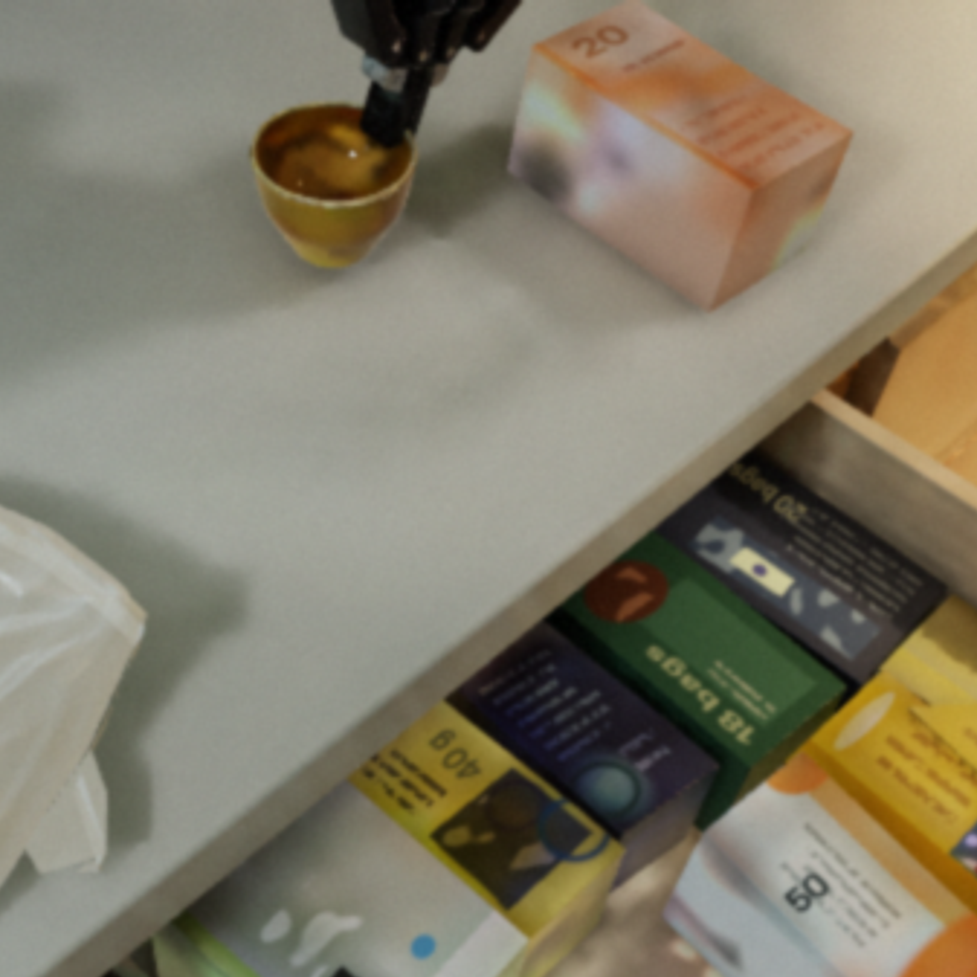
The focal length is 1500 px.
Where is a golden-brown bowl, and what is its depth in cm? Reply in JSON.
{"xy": [320, 175], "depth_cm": 67.6}
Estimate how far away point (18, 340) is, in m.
0.643
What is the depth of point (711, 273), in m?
0.654
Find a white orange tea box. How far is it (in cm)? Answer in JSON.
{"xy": [888, 972], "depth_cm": 60.0}
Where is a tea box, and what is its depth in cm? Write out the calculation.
Location: (653, 117)
Edges: (527, 67), (810, 240)
Size in pixels = sqrt((810 - 527)**2 + (240 - 67)**2) = 332 px
True size ~ 15.1 cm
Depth = focal length * true size / size in pixels = 1500 * 15.1 / 332 = 68.2 cm
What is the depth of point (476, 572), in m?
0.569
